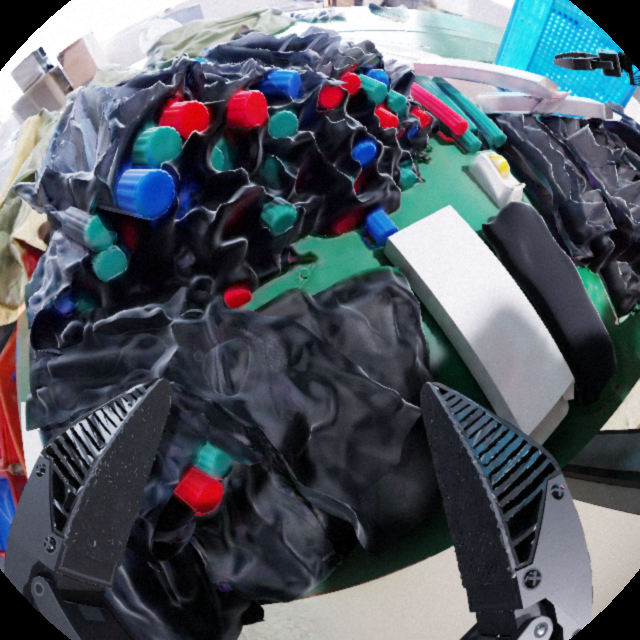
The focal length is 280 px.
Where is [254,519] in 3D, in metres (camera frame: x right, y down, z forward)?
(-0.071, 0.218, 0.245)

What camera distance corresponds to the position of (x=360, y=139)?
28.4cm

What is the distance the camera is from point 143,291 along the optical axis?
282 millimetres

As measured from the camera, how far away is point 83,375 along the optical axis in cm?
26.2

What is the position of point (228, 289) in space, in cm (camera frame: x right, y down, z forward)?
(-11.7, -3.9, 34.2)

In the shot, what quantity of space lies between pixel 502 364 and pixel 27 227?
0.849m

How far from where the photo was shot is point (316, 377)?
0.743ft

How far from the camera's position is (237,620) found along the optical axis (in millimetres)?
214

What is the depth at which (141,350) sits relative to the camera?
0.273 m

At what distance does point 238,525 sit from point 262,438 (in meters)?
0.109

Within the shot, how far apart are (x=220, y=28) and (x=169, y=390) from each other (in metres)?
1.699

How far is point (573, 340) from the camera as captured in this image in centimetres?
29.1

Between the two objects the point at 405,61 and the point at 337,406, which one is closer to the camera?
the point at 337,406

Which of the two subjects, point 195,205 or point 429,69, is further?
point 429,69

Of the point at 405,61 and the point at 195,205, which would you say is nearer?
the point at 195,205

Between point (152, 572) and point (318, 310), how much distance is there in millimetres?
389

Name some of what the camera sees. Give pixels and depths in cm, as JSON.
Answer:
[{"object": "crumpled black bag", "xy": [339, 402], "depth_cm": 22.8}, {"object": "small bag", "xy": [614, 273], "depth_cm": 32.3}, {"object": "long white box", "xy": [456, 274], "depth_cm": 32.7}]

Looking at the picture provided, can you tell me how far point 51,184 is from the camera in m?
0.190
